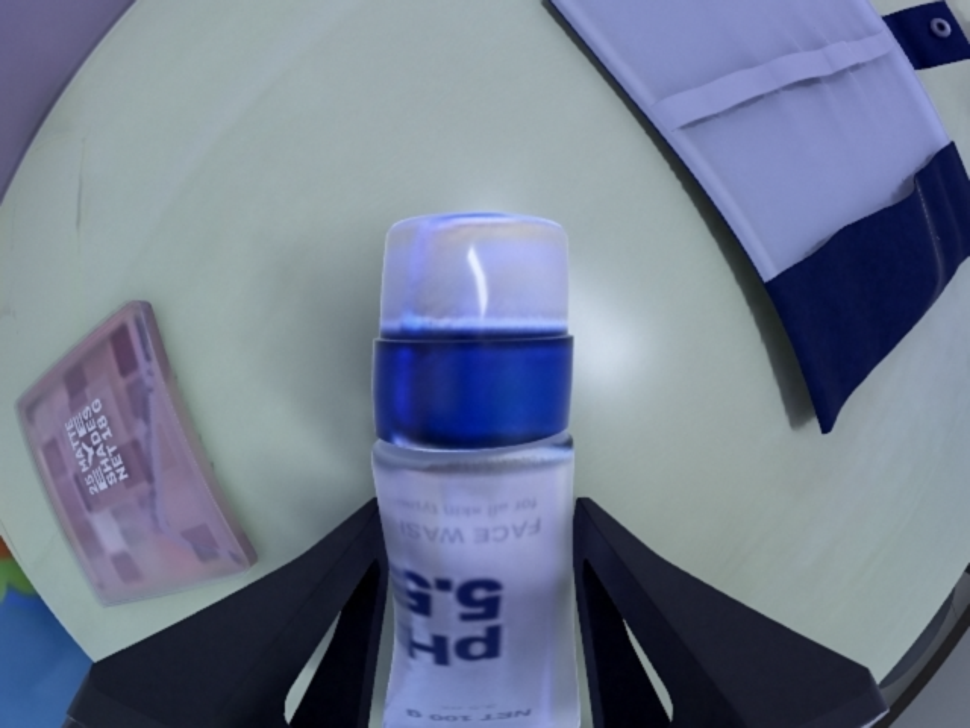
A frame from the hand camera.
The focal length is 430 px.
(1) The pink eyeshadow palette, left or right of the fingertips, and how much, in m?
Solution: 0.144m left, roughly.
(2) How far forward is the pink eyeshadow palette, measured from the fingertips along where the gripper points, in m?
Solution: Roughly 0.020m.
